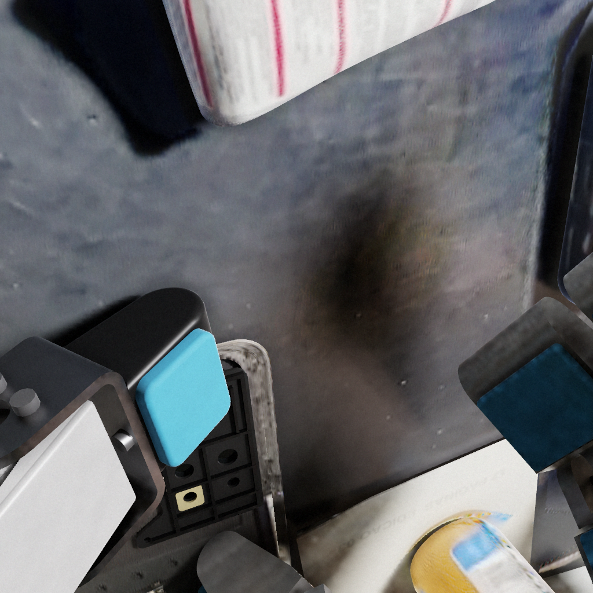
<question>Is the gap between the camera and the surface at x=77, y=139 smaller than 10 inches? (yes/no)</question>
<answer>yes</answer>
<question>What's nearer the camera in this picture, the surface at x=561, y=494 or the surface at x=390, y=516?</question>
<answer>the surface at x=390, y=516</answer>
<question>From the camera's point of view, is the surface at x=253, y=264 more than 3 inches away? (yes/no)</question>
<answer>yes</answer>
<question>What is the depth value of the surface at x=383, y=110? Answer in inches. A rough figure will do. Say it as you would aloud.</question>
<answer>five inches</answer>
